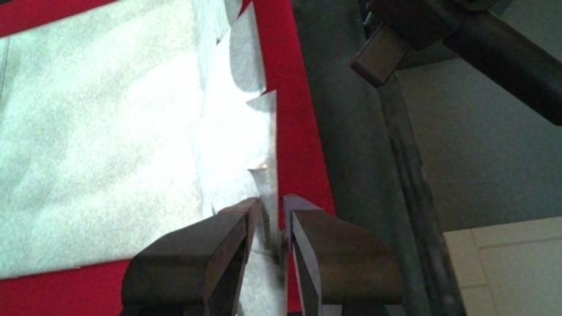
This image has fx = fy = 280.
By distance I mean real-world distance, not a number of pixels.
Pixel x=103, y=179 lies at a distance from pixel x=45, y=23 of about 23.9 cm.
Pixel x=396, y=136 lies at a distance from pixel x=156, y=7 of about 31.0 cm.
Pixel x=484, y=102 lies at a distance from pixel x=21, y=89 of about 128.4 cm.
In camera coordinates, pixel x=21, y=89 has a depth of 32.1 cm.
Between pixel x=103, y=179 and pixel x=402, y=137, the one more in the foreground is pixel x=103, y=179.
